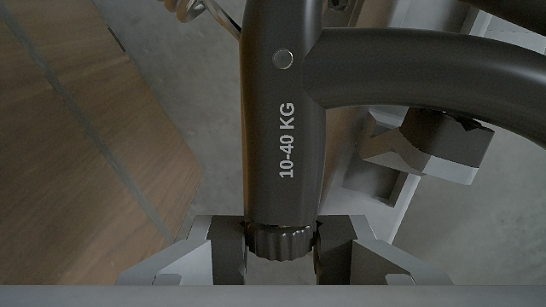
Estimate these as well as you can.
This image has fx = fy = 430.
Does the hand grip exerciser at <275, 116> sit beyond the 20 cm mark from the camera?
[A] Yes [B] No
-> [B]
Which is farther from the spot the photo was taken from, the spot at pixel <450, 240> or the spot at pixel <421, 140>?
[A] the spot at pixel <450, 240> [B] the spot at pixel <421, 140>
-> [A]
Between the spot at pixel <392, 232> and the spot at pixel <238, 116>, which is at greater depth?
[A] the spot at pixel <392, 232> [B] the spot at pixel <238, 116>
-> [B]
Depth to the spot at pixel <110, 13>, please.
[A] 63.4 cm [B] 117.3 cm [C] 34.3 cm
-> [A]
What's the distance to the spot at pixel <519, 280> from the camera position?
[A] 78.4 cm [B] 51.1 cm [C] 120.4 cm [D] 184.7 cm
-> [A]
